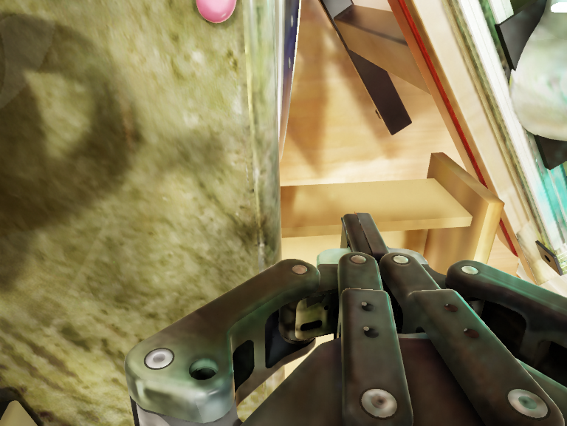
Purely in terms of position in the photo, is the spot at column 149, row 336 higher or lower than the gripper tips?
The spot at column 149, row 336 is lower in the photo.

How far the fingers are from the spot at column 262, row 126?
Roughly 13.5 cm.

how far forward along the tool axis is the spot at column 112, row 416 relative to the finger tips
Roughly 14.1 cm.

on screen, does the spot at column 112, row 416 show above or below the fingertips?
In the picture, the spot at column 112, row 416 is below the fingertips.

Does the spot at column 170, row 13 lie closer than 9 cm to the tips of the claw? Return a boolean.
false

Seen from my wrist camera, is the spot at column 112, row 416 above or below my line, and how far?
Looks like 26.6 cm down.

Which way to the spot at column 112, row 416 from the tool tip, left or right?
Going by the photo, left.

